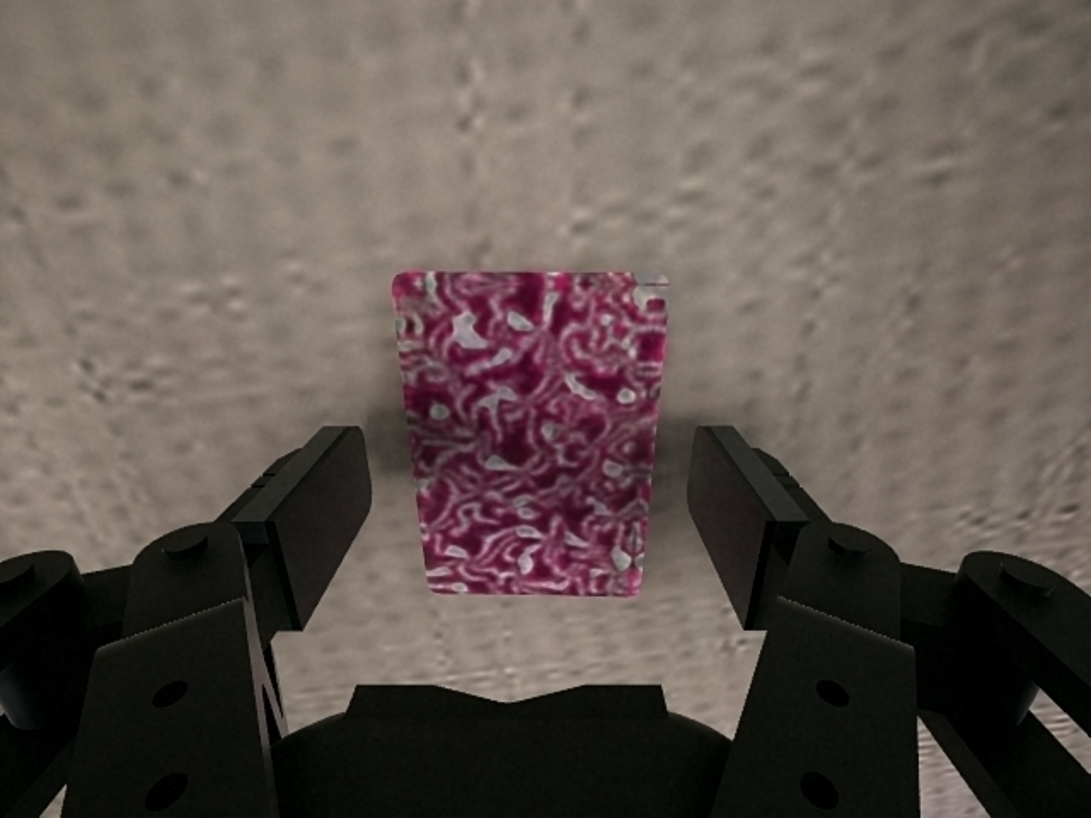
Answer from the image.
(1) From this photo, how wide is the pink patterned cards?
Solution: 5.8 cm
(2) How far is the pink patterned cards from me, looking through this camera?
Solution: 11.2 cm
